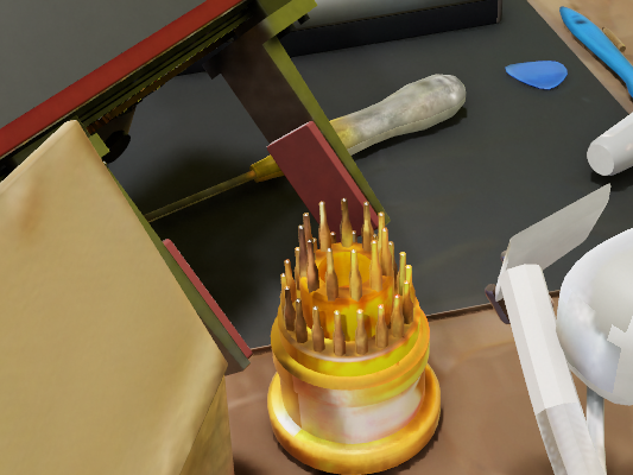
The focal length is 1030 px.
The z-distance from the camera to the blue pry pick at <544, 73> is 50.3 cm.
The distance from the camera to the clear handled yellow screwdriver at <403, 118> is 45.8 cm.
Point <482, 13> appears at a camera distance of 54.4 cm.
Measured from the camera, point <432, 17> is 53.9 cm away.
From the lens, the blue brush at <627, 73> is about 49.5 cm away.
